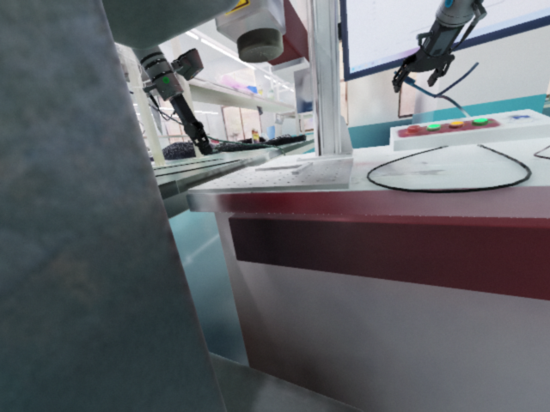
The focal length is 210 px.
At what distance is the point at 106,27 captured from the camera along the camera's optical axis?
110 millimetres

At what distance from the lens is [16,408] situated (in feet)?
0.258

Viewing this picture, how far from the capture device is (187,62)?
1.602 ft

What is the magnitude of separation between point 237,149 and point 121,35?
92.2 cm

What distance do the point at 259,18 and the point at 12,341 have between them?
572 mm

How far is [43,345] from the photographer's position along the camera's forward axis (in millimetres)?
86

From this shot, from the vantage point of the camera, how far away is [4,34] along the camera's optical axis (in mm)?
75

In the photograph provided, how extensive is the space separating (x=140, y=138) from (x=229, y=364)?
599 millimetres

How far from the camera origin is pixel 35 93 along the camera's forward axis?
83mm

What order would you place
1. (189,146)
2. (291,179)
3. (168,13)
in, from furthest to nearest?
(189,146) > (291,179) > (168,13)

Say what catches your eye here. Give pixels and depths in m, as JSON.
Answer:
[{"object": "control button box", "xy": [532, 129], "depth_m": 0.515}, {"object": "perforated plate", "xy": [312, 176], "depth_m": 0.387}]

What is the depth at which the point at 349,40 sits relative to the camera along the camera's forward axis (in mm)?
566

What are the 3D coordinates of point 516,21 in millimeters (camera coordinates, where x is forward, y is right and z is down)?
(454, 489, -380)

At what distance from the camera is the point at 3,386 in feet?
0.247

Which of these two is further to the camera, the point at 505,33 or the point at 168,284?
the point at 505,33

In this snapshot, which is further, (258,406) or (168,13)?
(258,406)

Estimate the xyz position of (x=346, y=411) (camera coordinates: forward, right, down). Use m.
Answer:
(0.417, 0.136, 0.406)

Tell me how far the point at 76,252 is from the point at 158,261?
0.155ft
